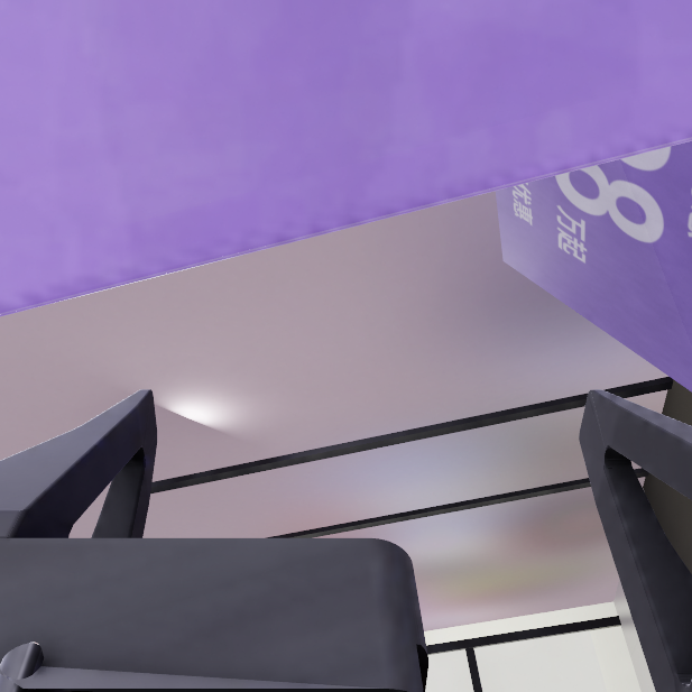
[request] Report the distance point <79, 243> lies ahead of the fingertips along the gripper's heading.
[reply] Close to 5.6 cm.
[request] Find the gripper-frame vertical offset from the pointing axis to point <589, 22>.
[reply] The gripper's vertical error to point <589, 22>, expressed in its own frame, is 7.7 cm up.
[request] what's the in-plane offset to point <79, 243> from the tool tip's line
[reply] 7.9 cm left and 1.8 cm up should do it.
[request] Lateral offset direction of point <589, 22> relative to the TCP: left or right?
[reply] It's right for point <589, 22>.
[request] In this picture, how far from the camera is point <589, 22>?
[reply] Depth: 19.3 cm.
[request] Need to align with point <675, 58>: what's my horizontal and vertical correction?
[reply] That's 7.6 cm right and 6.9 cm up.
